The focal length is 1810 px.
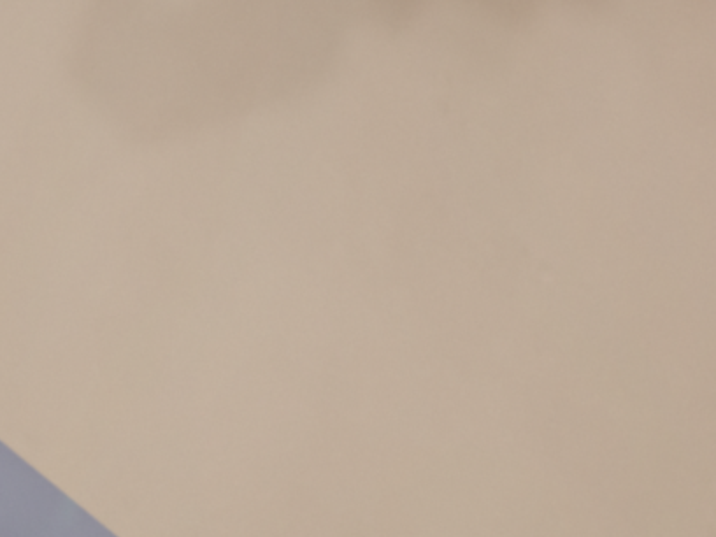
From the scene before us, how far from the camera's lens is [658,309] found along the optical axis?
32.6 centimetres

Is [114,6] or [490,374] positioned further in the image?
[114,6]

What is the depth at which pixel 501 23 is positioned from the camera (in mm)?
331

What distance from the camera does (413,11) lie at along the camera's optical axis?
13.34 inches

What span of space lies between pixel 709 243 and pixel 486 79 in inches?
1.98

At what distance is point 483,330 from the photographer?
343 millimetres

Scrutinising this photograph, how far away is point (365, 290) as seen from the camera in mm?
354

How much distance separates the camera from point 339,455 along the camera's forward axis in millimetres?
363

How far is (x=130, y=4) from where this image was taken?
0.369m

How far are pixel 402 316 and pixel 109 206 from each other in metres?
0.071

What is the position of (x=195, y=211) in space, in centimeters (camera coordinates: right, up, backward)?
(-3.3, 1.2, -37.0)

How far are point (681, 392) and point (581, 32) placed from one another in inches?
2.61

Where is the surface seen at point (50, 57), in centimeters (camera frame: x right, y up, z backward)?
(-6.6, 4.5, -38.1)

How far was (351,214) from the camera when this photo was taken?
13.87 inches

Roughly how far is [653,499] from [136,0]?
0.143 meters

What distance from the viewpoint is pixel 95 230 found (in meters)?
0.383

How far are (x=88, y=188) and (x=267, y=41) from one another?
0.055m

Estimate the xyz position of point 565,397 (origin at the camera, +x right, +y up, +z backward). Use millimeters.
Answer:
(38, -24, -337)
